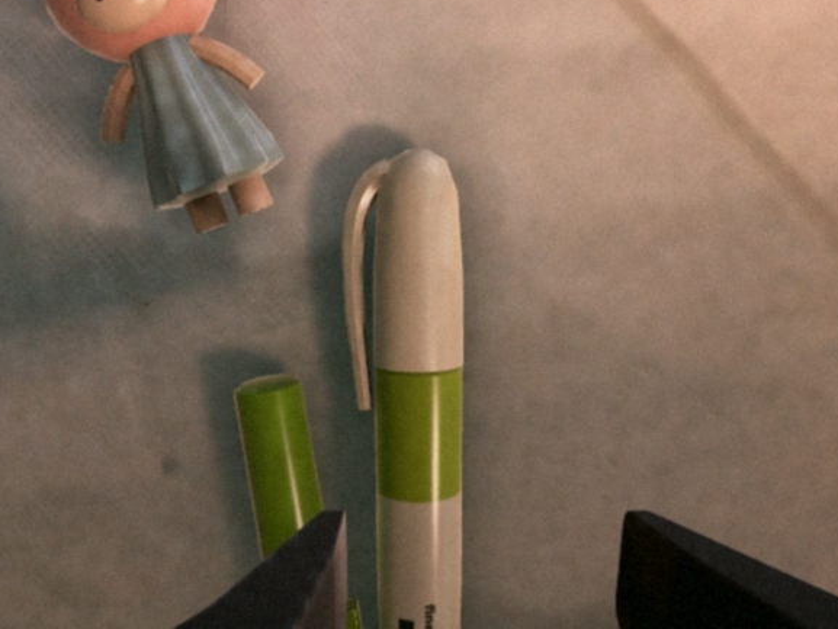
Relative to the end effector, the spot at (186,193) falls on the left.
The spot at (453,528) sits 5.9 centimeters from the gripper's fingertips.
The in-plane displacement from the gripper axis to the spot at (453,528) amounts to 0.1 centimeters to the right and 3.1 centimeters down.
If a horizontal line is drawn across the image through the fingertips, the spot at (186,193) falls above it.
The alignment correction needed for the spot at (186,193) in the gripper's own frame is 4.6 centimeters to the left and 3.4 centimeters up.
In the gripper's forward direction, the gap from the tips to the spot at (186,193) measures 5.2 centimeters.
